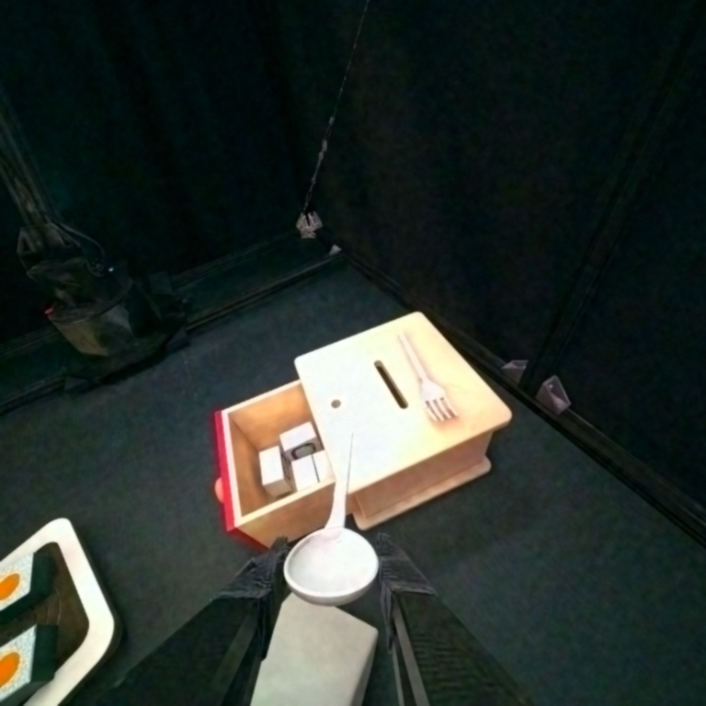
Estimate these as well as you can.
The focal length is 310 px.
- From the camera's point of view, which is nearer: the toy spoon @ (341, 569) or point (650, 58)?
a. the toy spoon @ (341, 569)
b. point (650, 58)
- a
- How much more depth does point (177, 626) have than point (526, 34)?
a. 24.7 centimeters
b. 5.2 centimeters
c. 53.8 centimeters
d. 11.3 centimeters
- b
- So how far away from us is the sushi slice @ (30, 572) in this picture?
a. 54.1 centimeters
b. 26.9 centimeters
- b
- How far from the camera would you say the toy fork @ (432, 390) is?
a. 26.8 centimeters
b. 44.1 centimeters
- a
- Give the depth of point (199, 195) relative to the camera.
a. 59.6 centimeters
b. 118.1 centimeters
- a
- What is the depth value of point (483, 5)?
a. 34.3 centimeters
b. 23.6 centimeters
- b
